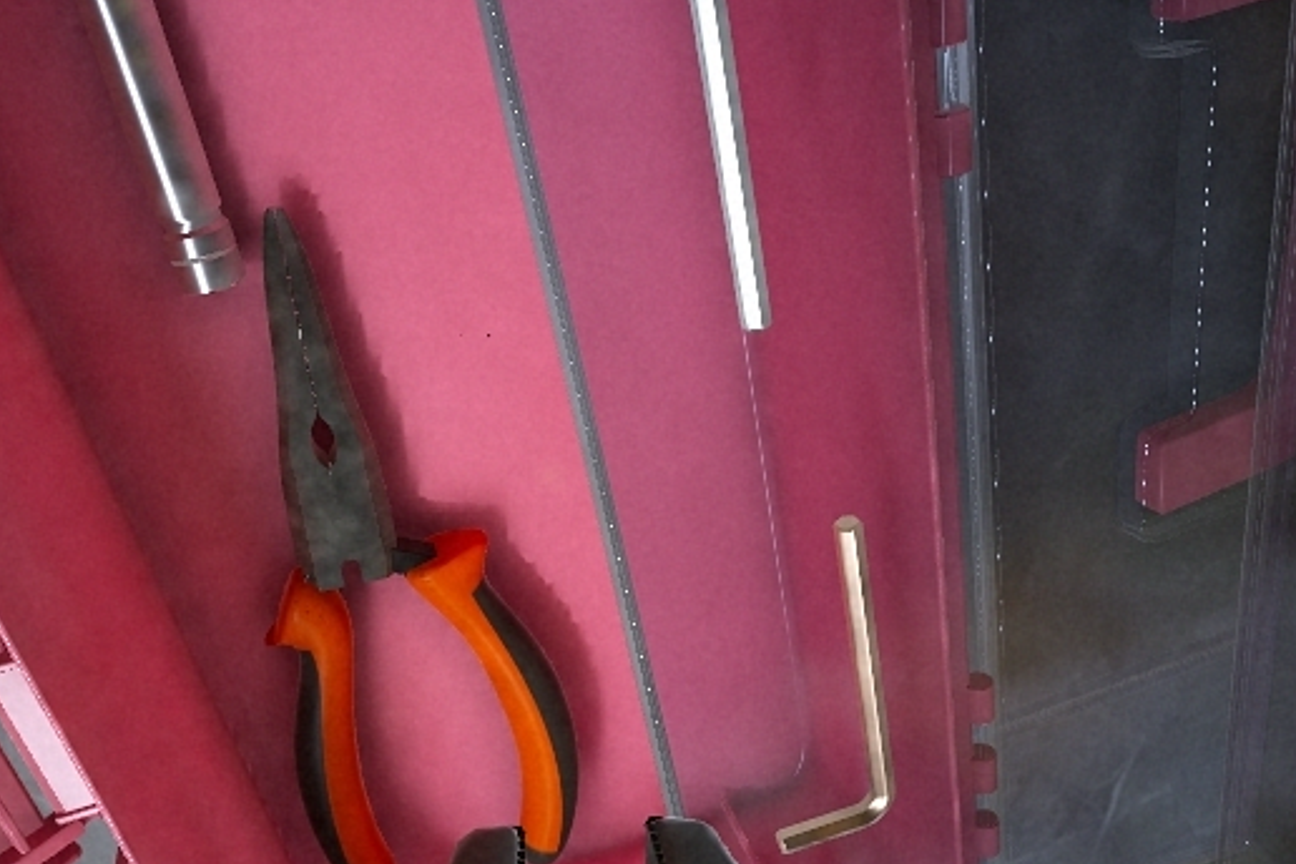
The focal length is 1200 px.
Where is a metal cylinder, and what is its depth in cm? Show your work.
Location: (179, 174)
Opposite edges: (126, 133), (190, 109)
Size in the image = √((190 - 126)² + (133 - 109)²) = 68 px
Actual size ≈ 1.1 cm
Distance = focal length × actual size / size in the image = 1200 × 1.1 / 68 = 19.4 cm
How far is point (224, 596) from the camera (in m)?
0.262
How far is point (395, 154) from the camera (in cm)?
22.4
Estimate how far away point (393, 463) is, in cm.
25.4
